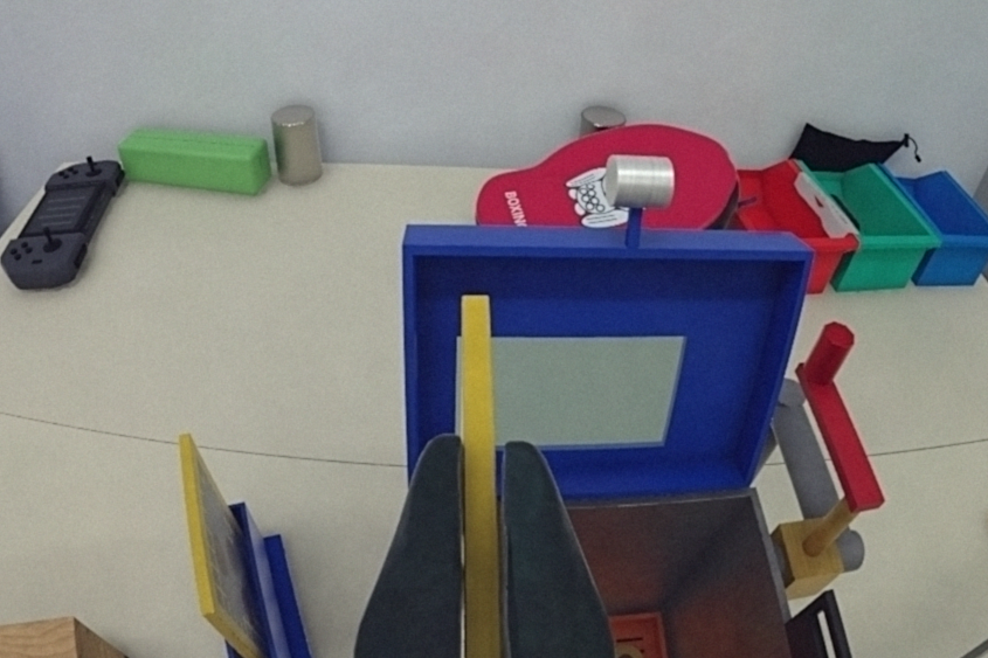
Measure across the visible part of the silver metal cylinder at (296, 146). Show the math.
Actual size ≈ 9.2 cm
Opposite edges: (291, 105), (302, 185)
Apparent size = √((302 − 291)² + (185 − 105)²) = 81 px
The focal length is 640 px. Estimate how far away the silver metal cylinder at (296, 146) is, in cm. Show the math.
Distance = focal length × actual size / apparent size = 640 × 9.2 / 81 = 72.7 cm
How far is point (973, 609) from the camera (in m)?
0.310
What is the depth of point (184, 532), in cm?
38.2
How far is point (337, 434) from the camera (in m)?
0.455
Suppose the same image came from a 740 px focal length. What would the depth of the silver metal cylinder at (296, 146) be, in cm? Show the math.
Distance = focal length × actual size / apparent size = 740 × 9.2 / 81 = 84.0 cm
